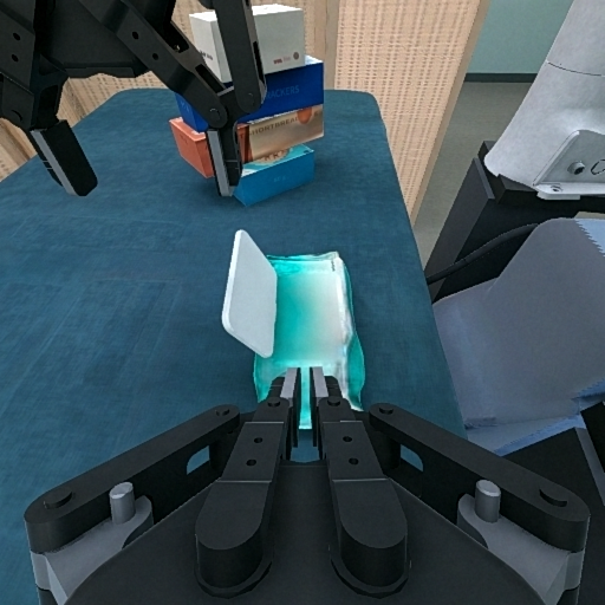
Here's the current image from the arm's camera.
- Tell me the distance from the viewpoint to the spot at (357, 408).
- Looks like 25 cm.
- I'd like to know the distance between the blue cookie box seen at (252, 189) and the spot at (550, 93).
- Close to 43 cm.
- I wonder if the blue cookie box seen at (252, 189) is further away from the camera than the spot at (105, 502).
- Yes
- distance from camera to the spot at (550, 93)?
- Depth: 39 cm.
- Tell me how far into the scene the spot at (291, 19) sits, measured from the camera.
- That's 37 cm.
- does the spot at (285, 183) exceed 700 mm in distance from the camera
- No
